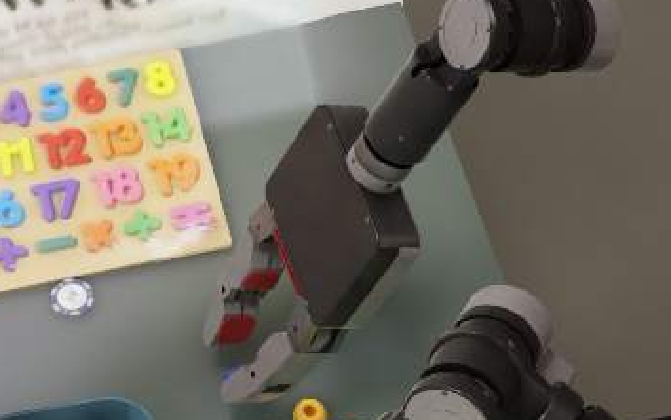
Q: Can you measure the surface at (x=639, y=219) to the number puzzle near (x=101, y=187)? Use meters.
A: 1.11
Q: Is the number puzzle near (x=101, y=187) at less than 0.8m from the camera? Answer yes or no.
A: No
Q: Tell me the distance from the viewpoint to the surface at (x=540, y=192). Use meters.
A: 2.62
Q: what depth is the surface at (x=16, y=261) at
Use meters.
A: 1.65
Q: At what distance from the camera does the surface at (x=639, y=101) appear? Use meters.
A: 2.72
